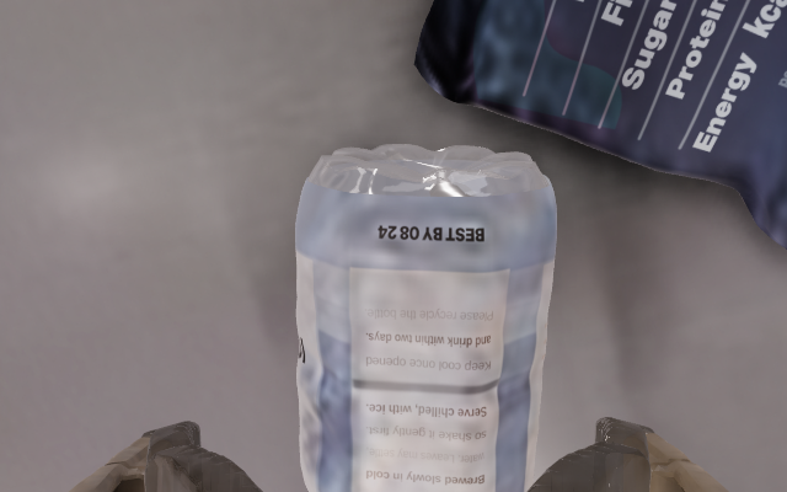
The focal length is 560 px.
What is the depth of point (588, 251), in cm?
17.1
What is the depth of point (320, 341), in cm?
13.0
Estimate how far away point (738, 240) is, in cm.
16.2
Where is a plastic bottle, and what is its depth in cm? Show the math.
Position in the image: (417, 337)
Opposite edges: (296, 317), (547, 317)
Span in the image = 547 - 296 = 251 px
Real span ≈ 5.9 cm
Distance = focal length * real span / span in the image = 560 * 5.9 / 251 = 13.2 cm
